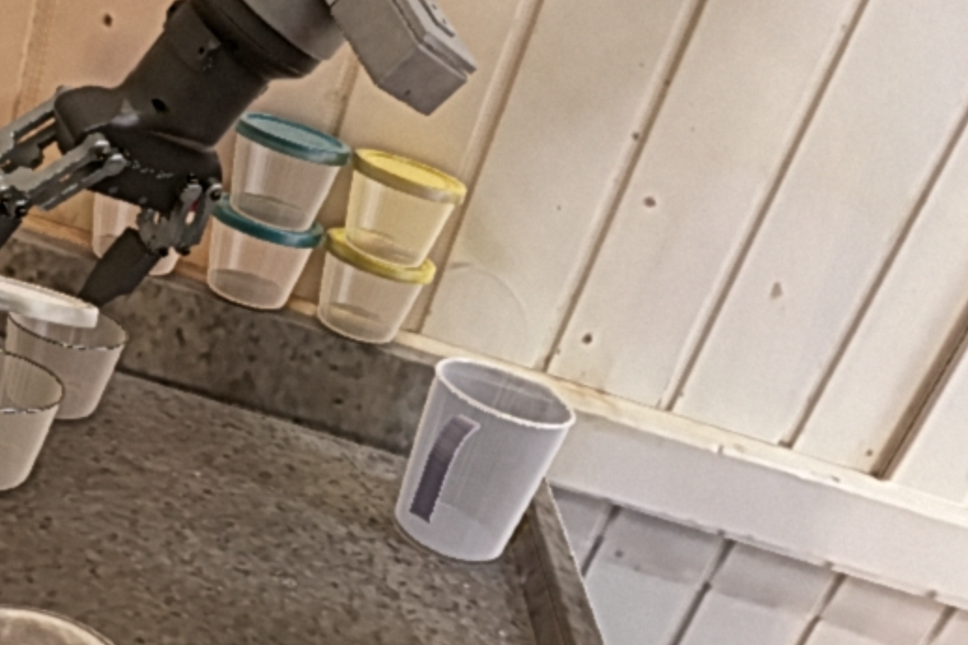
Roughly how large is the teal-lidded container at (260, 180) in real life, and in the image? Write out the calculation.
True size: about 6.1 cm
Opposite edges: (234, 173), (321, 202)
Size in pixels = sqrt((321 - 234)^2 + (202 - 173)^2) = 92 px
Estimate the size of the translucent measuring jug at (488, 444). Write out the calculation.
True size: about 13.1 cm
Opposite edges: (451, 556), (513, 370)
Size in pixels = sqrt((513 - 451)^2 + (556 - 370)^2) = 196 px
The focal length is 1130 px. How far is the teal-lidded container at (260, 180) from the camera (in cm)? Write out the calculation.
Depth = focal length * true size / size in pixels = 1130 * 6.1 / 92 = 74.9 cm
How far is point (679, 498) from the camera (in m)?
0.873
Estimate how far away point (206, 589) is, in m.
0.593
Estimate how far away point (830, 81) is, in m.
0.777
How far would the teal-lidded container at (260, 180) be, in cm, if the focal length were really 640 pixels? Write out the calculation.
Depth = focal length * true size / size in pixels = 640 * 6.1 / 92 = 42.4 cm
